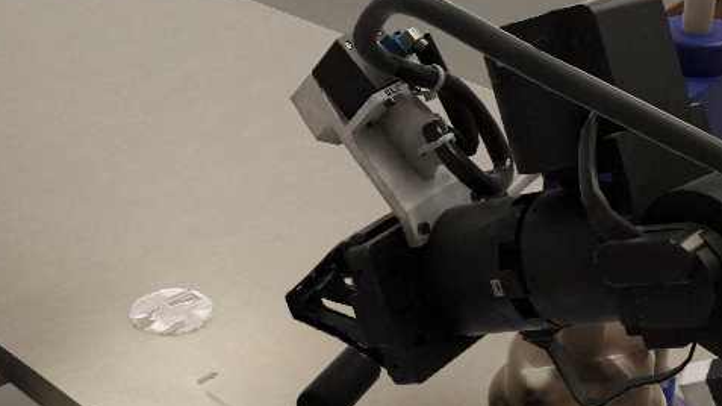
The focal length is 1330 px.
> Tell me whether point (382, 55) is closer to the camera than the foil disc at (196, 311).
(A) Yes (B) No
(A)
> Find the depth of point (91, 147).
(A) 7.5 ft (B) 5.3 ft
(B)
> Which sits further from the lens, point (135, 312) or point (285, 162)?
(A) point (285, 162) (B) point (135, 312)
(A)
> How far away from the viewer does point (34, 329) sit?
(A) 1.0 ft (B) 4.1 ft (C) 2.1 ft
(B)
